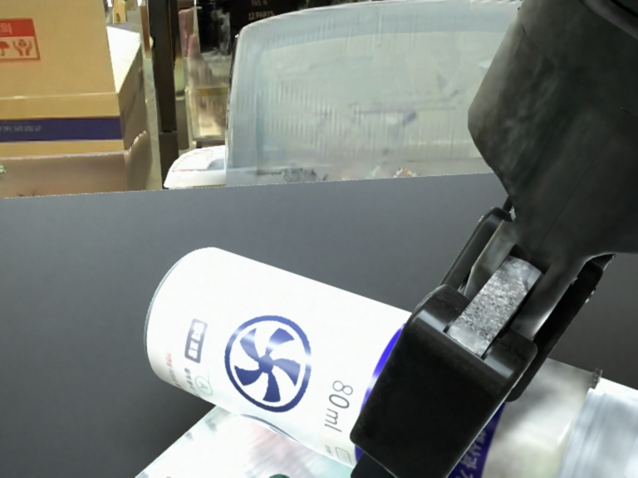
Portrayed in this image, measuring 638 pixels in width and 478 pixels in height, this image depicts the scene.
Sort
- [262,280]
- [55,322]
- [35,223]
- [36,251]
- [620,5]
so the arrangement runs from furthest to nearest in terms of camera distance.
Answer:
[35,223]
[36,251]
[55,322]
[262,280]
[620,5]

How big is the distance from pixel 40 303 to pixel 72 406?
105 mm

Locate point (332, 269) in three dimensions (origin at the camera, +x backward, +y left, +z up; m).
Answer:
(-0.516, -0.009, -0.020)

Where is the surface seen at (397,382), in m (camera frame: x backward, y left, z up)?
(-0.187, -0.019, -0.035)

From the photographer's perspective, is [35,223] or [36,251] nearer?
[36,251]

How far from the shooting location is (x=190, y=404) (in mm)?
397

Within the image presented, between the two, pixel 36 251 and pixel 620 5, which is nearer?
pixel 620 5

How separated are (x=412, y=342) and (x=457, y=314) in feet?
0.040

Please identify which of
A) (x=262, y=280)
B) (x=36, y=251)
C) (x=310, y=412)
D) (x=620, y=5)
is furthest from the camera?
(x=36, y=251)

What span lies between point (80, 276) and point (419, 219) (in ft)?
0.813

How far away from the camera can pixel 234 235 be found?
1.822 feet

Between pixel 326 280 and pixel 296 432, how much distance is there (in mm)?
232

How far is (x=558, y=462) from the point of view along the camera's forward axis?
22.8 cm

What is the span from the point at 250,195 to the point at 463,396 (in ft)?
1.480

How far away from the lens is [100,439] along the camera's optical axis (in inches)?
14.73

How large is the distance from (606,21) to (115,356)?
0.340 meters

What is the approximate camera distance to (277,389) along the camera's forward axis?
27.3 cm

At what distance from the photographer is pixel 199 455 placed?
0.335 meters

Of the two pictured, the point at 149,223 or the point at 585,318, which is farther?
the point at 149,223

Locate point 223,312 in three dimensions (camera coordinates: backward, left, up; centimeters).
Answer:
(-28.7, 3.6, -2.7)

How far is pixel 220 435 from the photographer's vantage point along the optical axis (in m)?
0.346

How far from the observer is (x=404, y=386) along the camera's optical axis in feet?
0.610

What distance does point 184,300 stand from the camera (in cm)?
29.5
